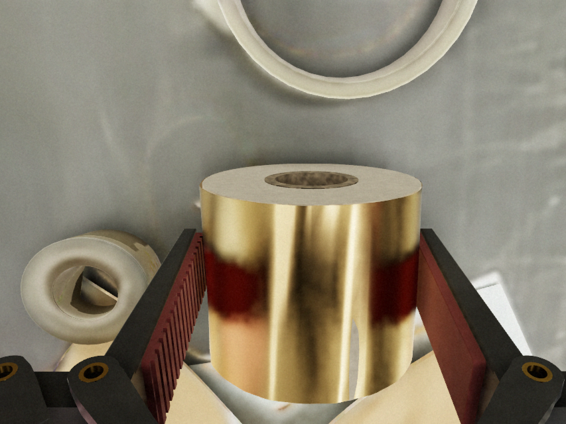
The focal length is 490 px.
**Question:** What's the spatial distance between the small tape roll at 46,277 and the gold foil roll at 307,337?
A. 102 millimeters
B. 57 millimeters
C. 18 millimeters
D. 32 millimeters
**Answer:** A

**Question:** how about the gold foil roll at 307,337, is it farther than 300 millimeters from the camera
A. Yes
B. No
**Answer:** B

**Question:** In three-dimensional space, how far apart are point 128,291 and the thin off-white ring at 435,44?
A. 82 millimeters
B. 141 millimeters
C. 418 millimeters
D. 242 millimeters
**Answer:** B

